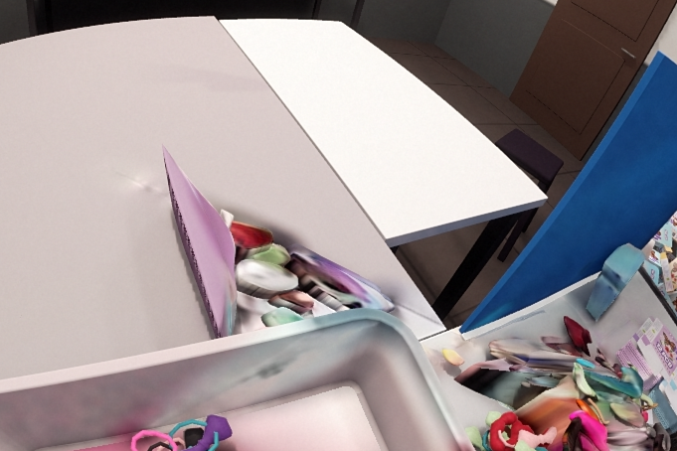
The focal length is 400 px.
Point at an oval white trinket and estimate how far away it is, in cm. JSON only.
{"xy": [257, 280], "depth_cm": 43.6}
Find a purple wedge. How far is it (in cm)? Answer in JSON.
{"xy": [210, 248], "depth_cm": 35.5}
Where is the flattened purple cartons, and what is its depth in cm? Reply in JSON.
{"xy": [656, 337], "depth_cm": 50.2}
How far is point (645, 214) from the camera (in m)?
0.504
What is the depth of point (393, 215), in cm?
58.7
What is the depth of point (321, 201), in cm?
56.8
